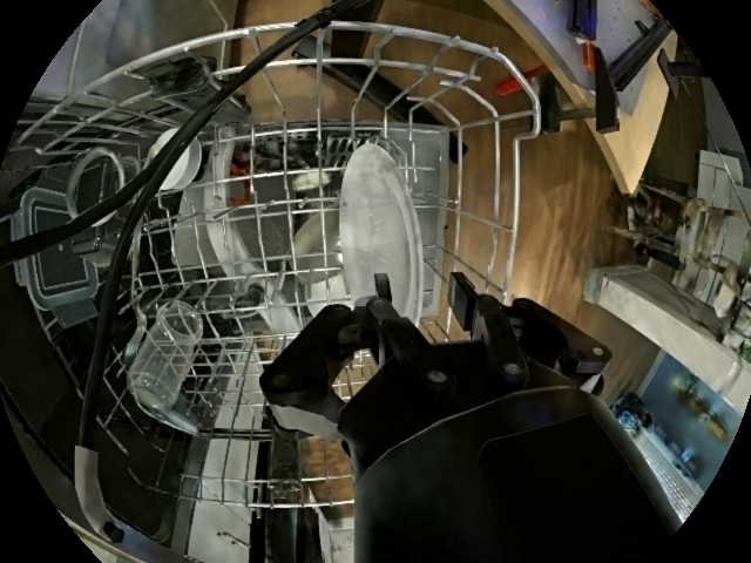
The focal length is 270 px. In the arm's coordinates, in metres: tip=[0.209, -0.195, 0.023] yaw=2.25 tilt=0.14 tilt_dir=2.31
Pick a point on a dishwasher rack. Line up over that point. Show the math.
Dishwasher rack: at (262, 293)
Where the gripper would land: (413, 281)
Gap right in the image ≈ -0.155 m
Gap up in the image ≈ -0.083 m
Image right, in the arm's axes = (cos(yaw), sin(yaw)) = (cos(2.25), sin(2.25)) = (-0.628, 0.778)
Image up, in the arm's axes = (-sin(yaw), cos(yaw)) = (-0.778, -0.628)
Move = gap right * image right + gap up * image up = -0.155 * (-0.628, 0.778) + (-0.083) * (-0.778, -0.628) = (0.162, -0.068) m
Goal = tip + move = (0.209, -0.195) + (0.162, -0.068) = (0.371, -0.263) m
Distance to move = sqrt(0.162^2 + (-0.068)^2) = 0.176 m
Lined up before the move (within 0.02 m)? 0.176 >= 0.02, so no
